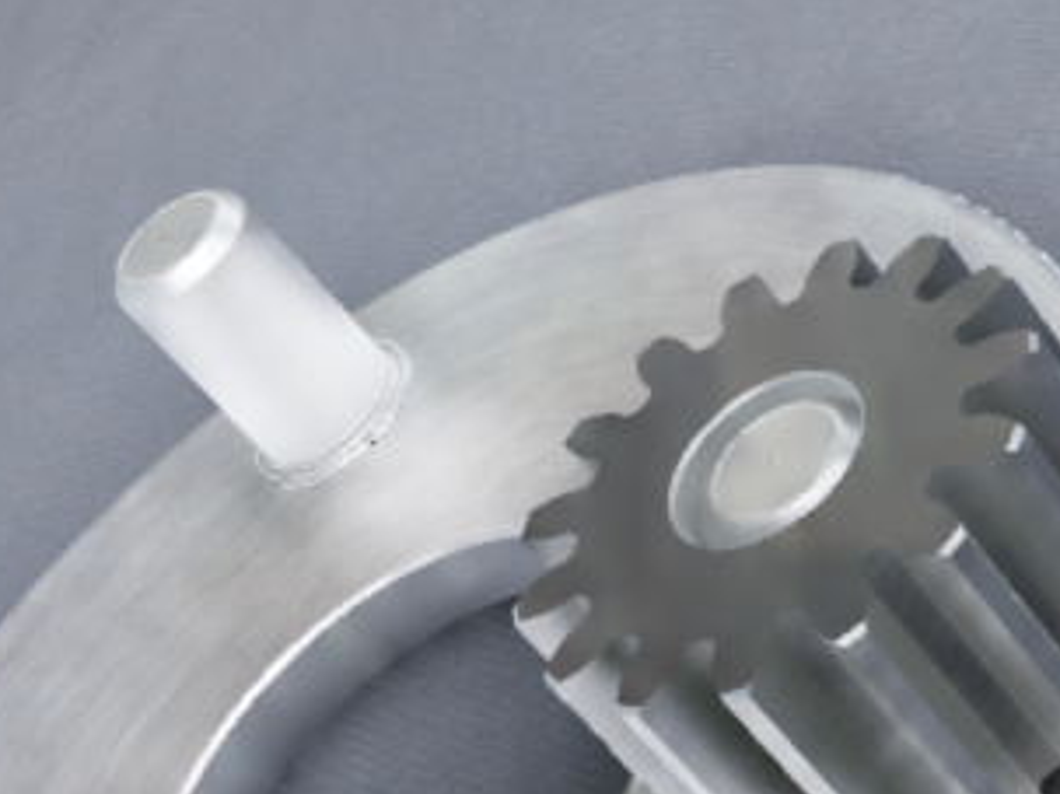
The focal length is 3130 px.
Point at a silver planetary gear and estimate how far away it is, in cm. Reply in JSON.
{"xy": [855, 718], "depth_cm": 21.0}
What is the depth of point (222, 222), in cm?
28.5
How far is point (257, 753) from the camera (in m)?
0.28
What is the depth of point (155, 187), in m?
0.37
